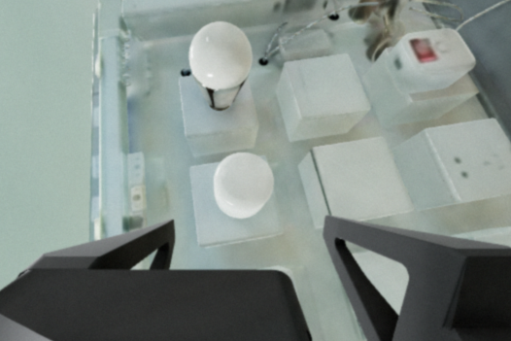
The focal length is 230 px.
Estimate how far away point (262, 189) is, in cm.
17.4
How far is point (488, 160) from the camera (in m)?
0.256
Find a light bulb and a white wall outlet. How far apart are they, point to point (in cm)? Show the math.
Light bulb: pixel (228, 58), depth: about 19.7 cm
White wall outlet: pixel (461, 158), depth: about 25.8 cm
Difference in the image plane: about 26.9 cm
Depth difference = 25.8 - 19.7 = 6.1 cm
Total distance = sqrt(difference in the image plane^2 + depth difference^2) = sqrt(26.9^2 + 6.1^2) = 27.6 cm
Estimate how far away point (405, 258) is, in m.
0.078
